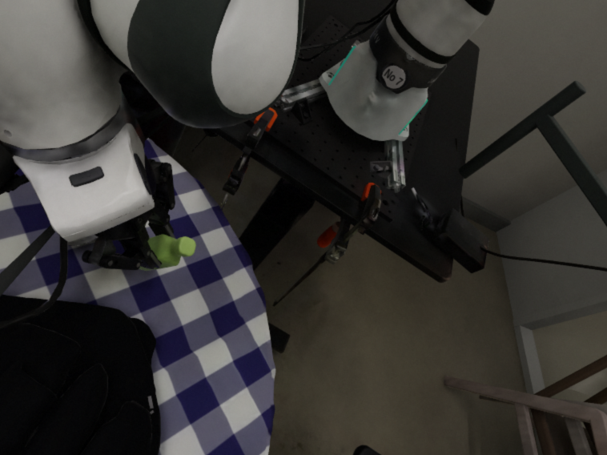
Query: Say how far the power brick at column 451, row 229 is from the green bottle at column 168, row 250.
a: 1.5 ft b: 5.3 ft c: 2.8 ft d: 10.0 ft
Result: a: 1.5 ft
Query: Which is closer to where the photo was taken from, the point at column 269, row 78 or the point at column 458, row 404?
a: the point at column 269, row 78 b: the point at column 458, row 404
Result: a: the point at column 269, row 78
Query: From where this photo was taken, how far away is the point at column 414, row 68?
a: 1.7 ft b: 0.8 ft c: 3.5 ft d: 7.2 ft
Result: a: 1.7 ft
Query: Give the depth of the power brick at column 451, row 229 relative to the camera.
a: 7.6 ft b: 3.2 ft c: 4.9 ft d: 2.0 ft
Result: d: 2.0 ft
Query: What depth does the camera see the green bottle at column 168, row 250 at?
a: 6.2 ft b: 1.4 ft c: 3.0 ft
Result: b: 1.4 ft
